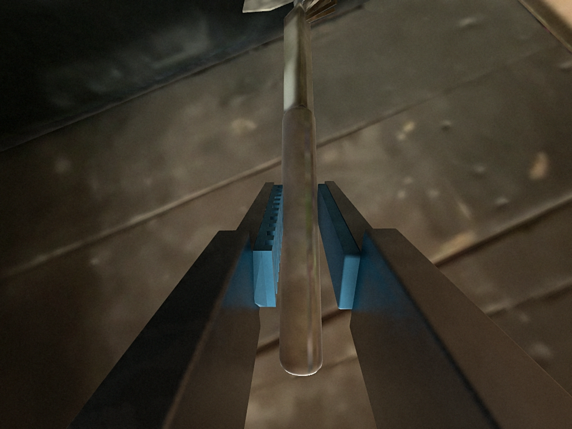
measured depth of the surface at column 276, row 22: 150 mm
the small round brush at column 294, row 306 z-depth: 72 mm
the surface at column 273, row 225 or the surface at column 148, row 345 in front: the surface at column 148, row 345
